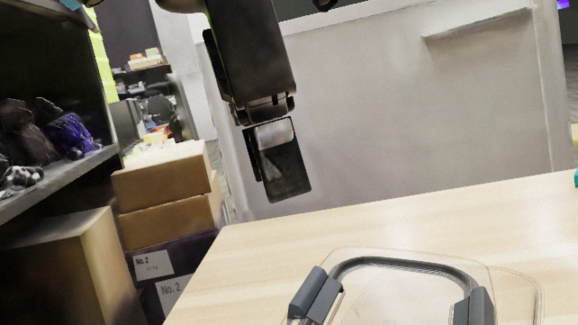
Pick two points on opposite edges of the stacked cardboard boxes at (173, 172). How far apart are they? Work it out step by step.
Real size ≈ 26.2 cm
Opposite edges: (113, 188), (209, 164)
Apparent size = √((209 - 113)² + (188 - 164)²) = 99 px
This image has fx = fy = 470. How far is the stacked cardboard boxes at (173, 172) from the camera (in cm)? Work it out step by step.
Distance from the camera = focal length × real size / apparent size = 470 × 26.2 / 99 = 124.4 cm
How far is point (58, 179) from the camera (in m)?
0.906
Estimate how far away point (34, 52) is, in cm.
122.4
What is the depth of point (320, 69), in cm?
156.8
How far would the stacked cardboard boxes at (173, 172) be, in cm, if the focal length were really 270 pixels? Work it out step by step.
Distance from the camera = focal length × real size / apparent size = 270 × 26.2 / 99 = 71.5 cm
